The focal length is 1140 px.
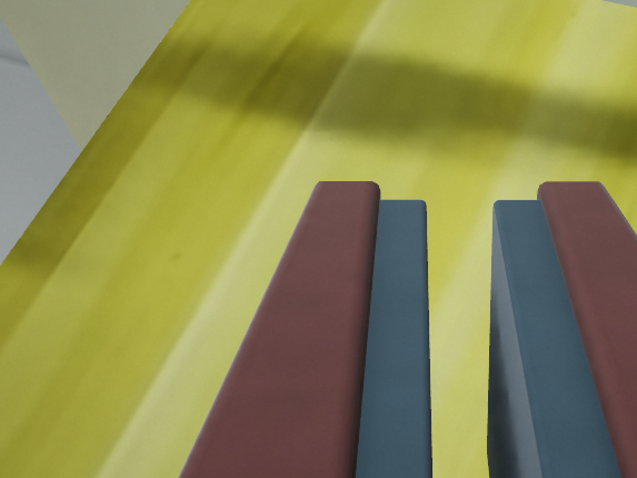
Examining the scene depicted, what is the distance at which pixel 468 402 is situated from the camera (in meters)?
0.48

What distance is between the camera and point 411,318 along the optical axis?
0.187 ft

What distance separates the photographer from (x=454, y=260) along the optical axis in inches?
20.52

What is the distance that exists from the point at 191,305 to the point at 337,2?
0.20 metres

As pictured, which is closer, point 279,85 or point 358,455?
point 358,455

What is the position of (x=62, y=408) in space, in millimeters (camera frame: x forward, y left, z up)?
(519, 112, -75)

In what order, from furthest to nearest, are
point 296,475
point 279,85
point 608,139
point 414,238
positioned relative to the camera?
point 279,85 > point 608,139 > point 414,238 > point 296,475

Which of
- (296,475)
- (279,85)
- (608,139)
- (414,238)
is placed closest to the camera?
(296,475)

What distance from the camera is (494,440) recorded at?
0.237ft

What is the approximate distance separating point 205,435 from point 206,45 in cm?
59.7

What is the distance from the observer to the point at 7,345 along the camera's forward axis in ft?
1.78

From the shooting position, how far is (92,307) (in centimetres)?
54.6

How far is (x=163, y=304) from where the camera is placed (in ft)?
1.77

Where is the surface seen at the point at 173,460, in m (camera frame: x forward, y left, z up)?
(0.494, 0.061, -0.094)

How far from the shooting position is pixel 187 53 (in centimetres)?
62.8

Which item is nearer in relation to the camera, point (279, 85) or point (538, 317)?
point (538, 317)

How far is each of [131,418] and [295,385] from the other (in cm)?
47.2

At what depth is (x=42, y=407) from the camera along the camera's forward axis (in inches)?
20.52

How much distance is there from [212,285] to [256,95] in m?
0.12

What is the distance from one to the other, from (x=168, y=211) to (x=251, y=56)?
0.10 m

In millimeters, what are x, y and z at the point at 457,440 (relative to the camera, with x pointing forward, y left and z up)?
(473, -58, -83)

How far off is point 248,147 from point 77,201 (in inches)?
3.52
